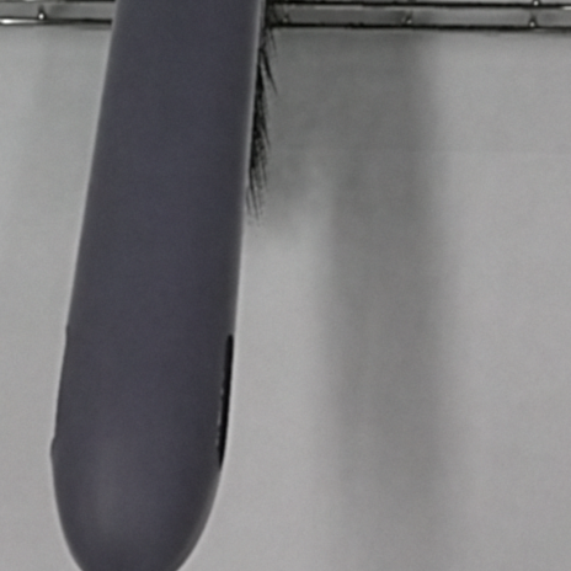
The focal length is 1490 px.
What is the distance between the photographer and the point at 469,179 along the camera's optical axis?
43.3 cm

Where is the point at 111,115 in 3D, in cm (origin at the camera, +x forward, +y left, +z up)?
(27.2, 3.2, 3.1)

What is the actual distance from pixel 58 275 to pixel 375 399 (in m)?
0.096

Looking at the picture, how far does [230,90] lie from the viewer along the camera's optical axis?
0.909ft

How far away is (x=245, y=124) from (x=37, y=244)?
160 mm

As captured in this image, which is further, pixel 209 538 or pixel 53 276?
pixel 53 276

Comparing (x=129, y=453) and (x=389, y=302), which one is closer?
(x=129, y=453)

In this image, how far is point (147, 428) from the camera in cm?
23.2

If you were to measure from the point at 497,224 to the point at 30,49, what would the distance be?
0.493ft

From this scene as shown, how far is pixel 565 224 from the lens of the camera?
16.78 inches

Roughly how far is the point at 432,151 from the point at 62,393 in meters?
0.219

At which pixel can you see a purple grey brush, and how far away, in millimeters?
(159, 505), 229 millimeters

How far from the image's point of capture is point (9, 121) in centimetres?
44.2

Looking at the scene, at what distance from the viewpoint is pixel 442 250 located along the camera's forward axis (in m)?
0.423

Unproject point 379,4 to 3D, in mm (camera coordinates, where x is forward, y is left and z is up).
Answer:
(443, -28, 83)

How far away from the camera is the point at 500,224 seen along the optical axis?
0.426 m

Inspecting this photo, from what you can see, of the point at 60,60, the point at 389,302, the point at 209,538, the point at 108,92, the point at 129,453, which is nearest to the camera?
the point at 129,453

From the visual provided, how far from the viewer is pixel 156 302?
24.5cm
